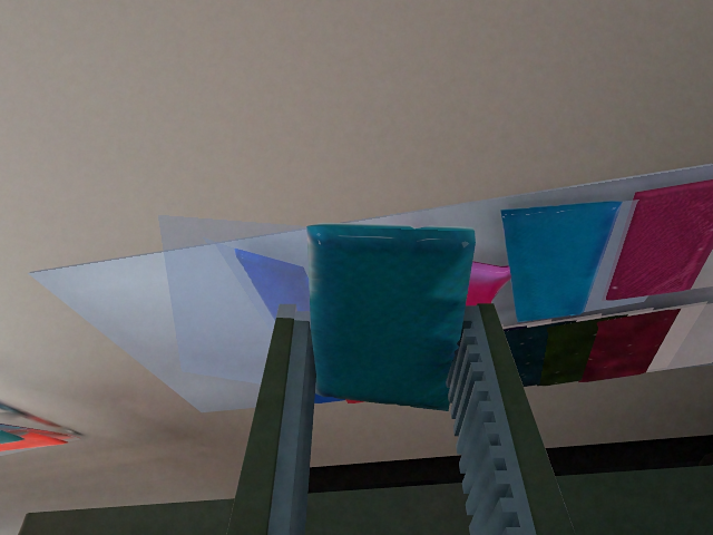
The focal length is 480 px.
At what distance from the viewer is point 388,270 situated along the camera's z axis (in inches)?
3.11

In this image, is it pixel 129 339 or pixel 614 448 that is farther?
pixel 614 448

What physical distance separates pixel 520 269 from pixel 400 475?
0.255 m

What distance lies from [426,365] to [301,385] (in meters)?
0.032

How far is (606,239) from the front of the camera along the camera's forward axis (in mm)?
164

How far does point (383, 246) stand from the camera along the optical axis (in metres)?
0.075

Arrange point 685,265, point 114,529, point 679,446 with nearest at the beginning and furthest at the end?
point 685,265, point 114,529, point 679,446

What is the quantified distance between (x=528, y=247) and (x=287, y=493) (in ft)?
0.407

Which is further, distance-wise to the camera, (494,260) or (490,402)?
(494,260)

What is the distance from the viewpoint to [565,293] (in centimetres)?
18.7

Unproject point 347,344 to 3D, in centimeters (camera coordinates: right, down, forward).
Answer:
(-0.2, 1.6, 9.8)

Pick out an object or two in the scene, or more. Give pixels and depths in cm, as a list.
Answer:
- teal packet (383, 279): 8.1 cm
- blue packet (575, 279): 17.9 cm

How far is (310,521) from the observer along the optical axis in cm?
22.8

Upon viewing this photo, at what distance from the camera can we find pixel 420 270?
7.9 centimetres

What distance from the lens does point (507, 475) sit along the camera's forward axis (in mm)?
72

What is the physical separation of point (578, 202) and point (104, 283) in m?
0.180

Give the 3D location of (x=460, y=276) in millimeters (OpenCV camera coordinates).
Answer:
(18, 2, 81)

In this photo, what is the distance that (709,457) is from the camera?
0.309 meters
